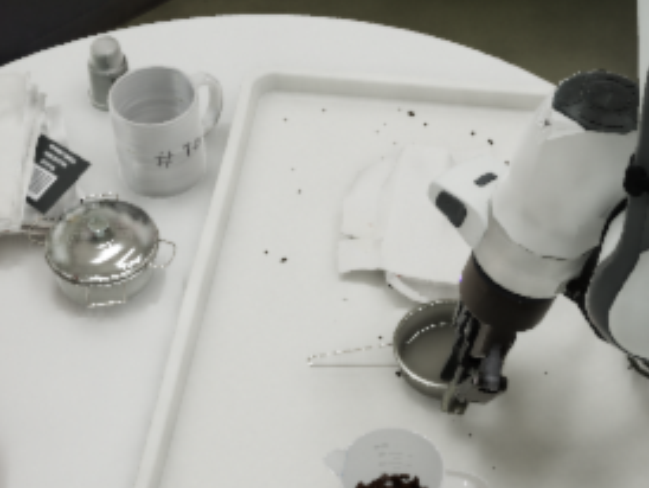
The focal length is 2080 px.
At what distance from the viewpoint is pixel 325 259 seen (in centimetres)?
186.7

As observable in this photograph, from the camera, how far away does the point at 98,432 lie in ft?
5.750

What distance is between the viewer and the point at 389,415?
5.727ft

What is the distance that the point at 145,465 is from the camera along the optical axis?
169.2cm

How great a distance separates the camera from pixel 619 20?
3144 millimetres

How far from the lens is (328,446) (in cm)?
172.7

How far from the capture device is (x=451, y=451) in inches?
67.65

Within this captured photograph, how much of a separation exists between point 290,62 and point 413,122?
151 millimetres

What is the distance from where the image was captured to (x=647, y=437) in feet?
5.643

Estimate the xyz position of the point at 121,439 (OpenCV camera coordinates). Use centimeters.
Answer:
(-16.8, 16.2, 174.7)

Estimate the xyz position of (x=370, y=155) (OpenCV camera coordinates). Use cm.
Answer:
(4.3, -8.3, 195.4)

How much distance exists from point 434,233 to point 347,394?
18.1cm
